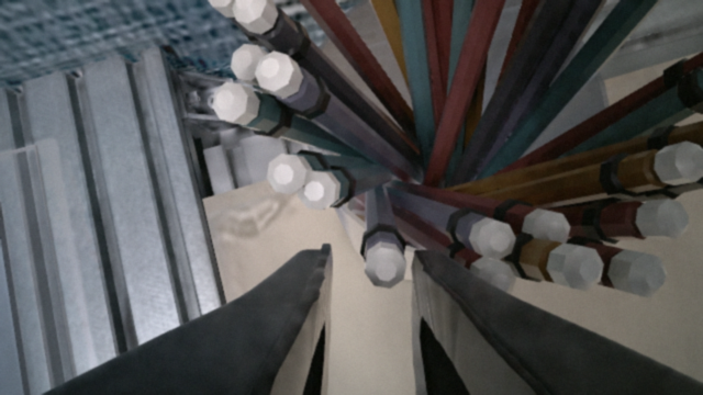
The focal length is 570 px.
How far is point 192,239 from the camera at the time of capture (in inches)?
10.48

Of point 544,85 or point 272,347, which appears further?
point 544,85

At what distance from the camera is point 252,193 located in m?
0.271

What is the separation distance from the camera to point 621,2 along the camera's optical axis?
0.423ft

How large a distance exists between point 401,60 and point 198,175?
0.522 ft

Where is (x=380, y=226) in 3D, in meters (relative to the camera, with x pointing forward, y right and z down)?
(0.106, 0.005, 0.005)

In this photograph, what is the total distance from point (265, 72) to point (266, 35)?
0.054ft

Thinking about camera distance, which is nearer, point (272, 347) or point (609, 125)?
point (272, 347)

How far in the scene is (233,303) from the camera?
0.218 ft

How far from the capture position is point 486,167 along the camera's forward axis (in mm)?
187

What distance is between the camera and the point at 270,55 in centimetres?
9.4

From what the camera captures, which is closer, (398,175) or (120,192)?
(398,175)

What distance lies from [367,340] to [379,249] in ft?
0.560

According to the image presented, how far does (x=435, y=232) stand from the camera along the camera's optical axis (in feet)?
0.416

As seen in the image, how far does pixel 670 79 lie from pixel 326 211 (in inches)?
6.79

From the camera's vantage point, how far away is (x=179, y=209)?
0.270 metres

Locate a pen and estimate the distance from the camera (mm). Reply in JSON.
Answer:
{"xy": [381, 248], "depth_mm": 92}

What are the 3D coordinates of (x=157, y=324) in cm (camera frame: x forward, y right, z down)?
(25.7, -8.7, 5.7)
